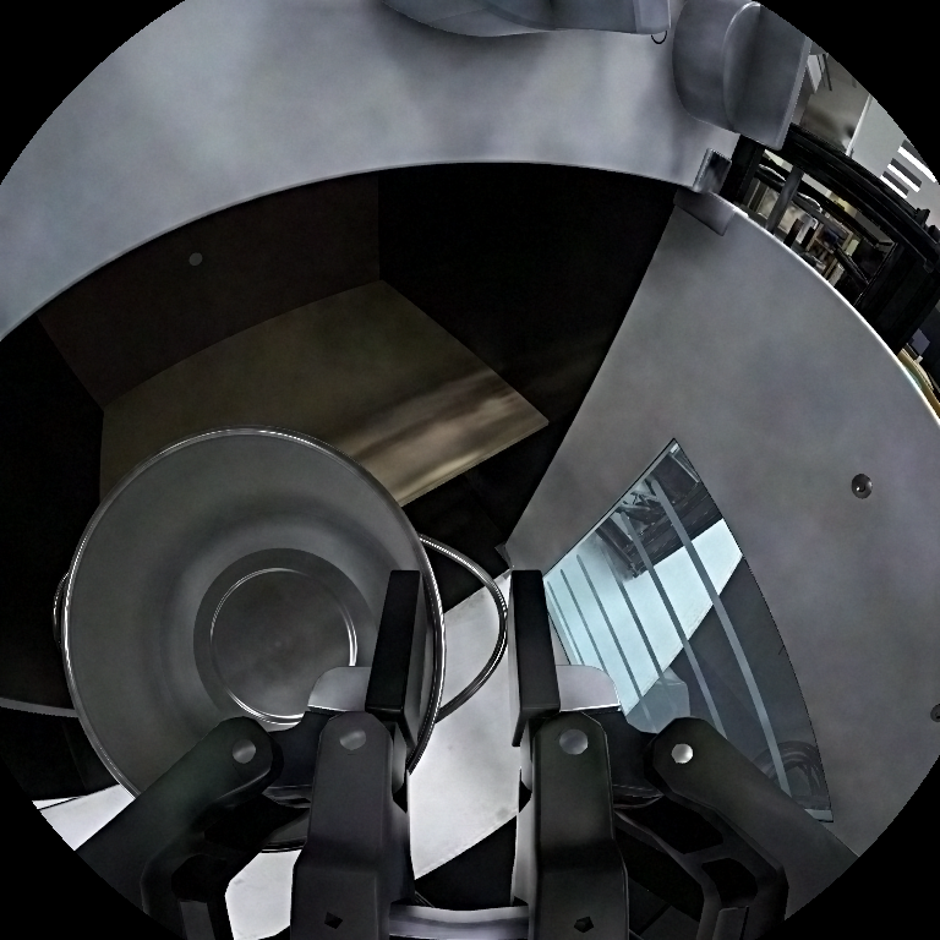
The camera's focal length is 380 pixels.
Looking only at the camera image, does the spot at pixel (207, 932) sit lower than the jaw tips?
Yes.
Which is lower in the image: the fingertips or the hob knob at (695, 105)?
In the image, the fingertips appear lower than the hob knob at (695, 105).
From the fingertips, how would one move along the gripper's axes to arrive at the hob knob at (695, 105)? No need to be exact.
About 2 inches to the right, 5 inches up and 1 inch forward.
